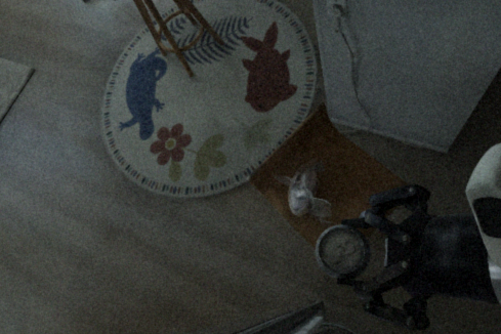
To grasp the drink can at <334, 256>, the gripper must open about 64 millimetres.
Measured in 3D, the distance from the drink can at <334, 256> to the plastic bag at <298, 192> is 483 millimetres.
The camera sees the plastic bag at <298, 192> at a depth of 849 millimetres.
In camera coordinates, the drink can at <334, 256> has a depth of 373 millimetres.
